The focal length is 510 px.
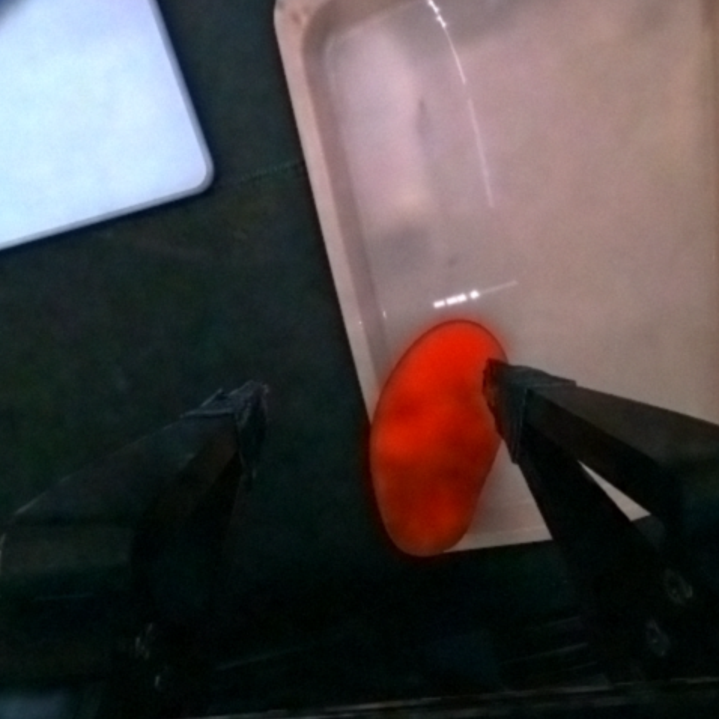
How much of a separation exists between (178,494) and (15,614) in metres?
0.026

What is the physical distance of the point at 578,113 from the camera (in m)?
0.167

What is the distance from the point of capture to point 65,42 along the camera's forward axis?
15.6 cm

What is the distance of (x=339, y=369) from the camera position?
0.653ft

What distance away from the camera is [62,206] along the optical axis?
0.563 feet

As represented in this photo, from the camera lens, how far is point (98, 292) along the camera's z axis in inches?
7.37

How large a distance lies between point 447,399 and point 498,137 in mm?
92

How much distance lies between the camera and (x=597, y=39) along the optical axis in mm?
161

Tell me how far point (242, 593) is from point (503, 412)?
0.160 metres

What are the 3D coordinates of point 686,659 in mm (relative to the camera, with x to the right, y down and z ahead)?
(48, 44, 76)

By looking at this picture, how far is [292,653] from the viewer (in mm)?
192

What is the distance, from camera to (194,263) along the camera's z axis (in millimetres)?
184

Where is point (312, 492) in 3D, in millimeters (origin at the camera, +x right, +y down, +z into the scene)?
(-20, 55, 217)

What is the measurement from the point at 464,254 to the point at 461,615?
0.460 ft

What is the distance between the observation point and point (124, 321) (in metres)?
0.191

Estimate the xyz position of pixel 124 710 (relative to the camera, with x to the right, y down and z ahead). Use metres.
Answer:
(-0.031, 0.046, 0.069)
